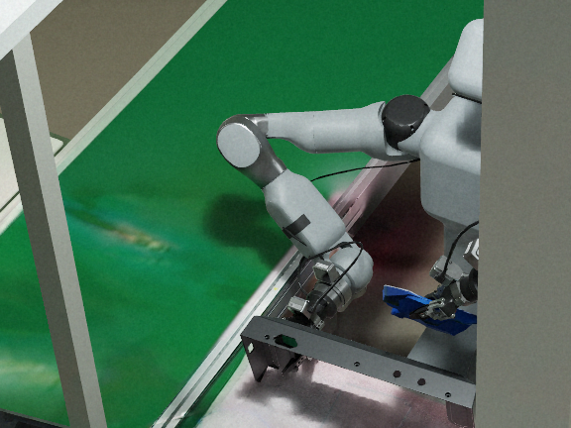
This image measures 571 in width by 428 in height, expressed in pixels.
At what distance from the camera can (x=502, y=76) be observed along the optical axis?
2.19 metres

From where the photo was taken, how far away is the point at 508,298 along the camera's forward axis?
8.018ft

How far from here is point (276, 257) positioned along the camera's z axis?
408.0cm

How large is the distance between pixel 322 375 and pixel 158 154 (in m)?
0.81

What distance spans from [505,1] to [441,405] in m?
1.74

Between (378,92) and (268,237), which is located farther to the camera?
(378,92)

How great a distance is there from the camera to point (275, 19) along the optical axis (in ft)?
15.34

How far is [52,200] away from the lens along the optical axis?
9.648 ft

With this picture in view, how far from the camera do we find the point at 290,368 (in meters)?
3.73

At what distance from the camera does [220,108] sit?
4447 mm

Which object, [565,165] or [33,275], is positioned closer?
[565,165]

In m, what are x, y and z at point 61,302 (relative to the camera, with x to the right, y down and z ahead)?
(-0.368, 0.146, 3.087)

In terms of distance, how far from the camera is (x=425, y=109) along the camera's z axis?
3.78 m

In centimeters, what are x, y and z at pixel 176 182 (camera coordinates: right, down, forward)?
(-24.7, -7.1, 426.8)

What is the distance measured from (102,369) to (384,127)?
30.11 inches

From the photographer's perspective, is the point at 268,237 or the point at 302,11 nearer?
the point at 268,237

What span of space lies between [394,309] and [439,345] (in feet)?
3.29
